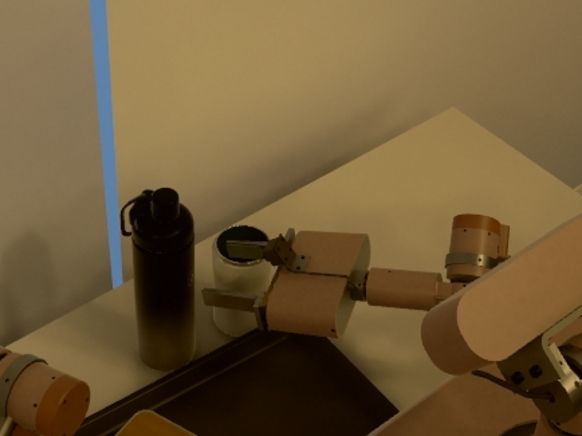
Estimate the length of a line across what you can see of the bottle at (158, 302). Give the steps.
Physical size ≈ 7.2 cm
Edges: (135, 303), (195, 302)
Size in pixels = √((195 - 135)² + (303 - 302)²) = 60 px
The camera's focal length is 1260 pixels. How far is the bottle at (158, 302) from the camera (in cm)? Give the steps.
Distance = focal length · physical size / size in pixels = 1260 · 7.2 / 60 = 151.2 cm
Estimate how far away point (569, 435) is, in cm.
77.9
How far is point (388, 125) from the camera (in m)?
2.128
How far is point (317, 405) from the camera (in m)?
1.554
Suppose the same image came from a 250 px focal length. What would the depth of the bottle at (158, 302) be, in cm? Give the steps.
Distance = focal length · physical size / size in pixels = 250 · 7.2 / 60 = 30.0 cm
